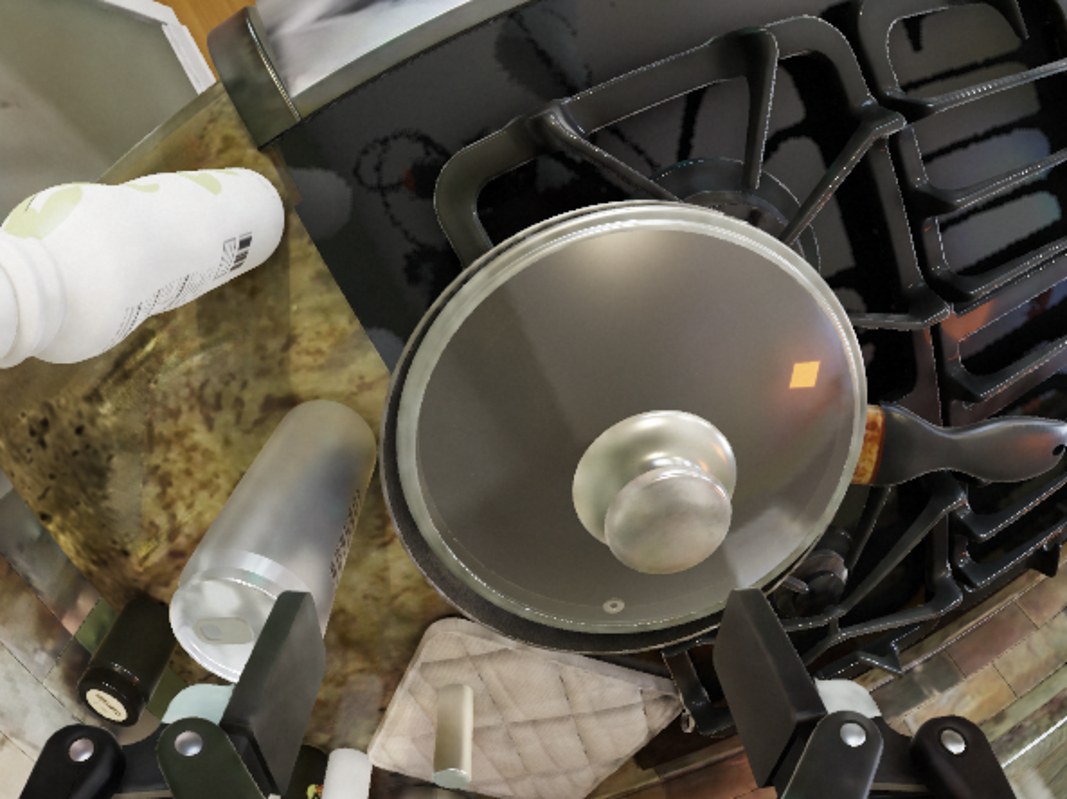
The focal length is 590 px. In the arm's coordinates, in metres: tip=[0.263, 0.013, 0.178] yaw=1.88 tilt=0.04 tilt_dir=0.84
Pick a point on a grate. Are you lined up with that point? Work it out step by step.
Grate: pixel (810, 36)
Going straight down, the gripper lands at: (500, 429)
Offset right in the image ≈ 0.150 m
Offset up in the image ≈ 0.167 m
Image right, in the arm's axes = (cos(yaw), sin(yaw)) = (cos(1.88), sin(1.88)) = (-0.304, 0.953)
Image up, in the arm's axes = (-sin(yaw), cos(yaw)) = (-0.953, -0.304)
Move = offset right × image right + offset up × image up = 0.150 × (-0.304, 0.953) + 0.167 × (-0.953, -0.304) = (-0.205, 0.092) m
New position = tip + move = (0.263, 0.013) + (-0.205, 0.092) = (0.058, 0.105) m
Length of the move = √((-0.205)² + 0.092²) = 0.225 m
Lined up (within 0.02 m)? 0.225 ≥ 0.02, so no
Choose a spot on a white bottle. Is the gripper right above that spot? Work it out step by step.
White bottle: pixel (90, 258)
Going straight down, the gripper lands at: (500, 429)
Offset right in the image ≈ -0.107 m
Offset up in the image ≈ 0.075 m
Image right, in the arm's axes = (cos(yaw), sin(yaw)) = (cos(1.88), sin(1.88)) = (-0.304, 0.953)
Image up, in the arm's axes = (-sin(yaw), cos(yaw)) = (-0.953, -0.304)
Move = offset right × image right + offset up × image up = -0.107 × (-0.304, 0.953) + 0.075 × (-0.953, -0.304) = (-0.039, -0.125) m
New position = tip + move = (0.263, 0.013) + (-0.039, -0.125) = (0.224, -0.112) m
Length of the move = √((-0.039)² + (-0.125)²) = 0.131 m
Lined up (within 0.02 m)? 0.131 ≥ 0.02, so no
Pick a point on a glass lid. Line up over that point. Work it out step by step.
Glass lid: pixel (573, 357)
Going straight down, the gripper lands at: (500, 429)
Offset right in the image ≈ 0.023 m
Offset up in the image ≈ 0.027 m
Image right, in the arm's axes = (cos(yaw), sin(yaw)) = (cos(1.88), sin(1.88)) = (-0.304, 0.953)
Image up, in the arm's axes = (-sin(yaw), cos(yaw)) = (-0.953, -0.304)
Move = offset right × image right + offset up × image up = 0.023 × (-0.304, 0.953) + 0.027 × (-0.953, -0.304) = (-0.033, 0.014) m
New position = tip + move = (0.263, 0.013) + (-0.033, 0.014) = (0.230, 0.027) m
Length of the move = √((-0.033)² + 0.014²) = 0.036 m
Lined up before the move (within 0.02 m)? 0.036 ≥ 0.02, so no
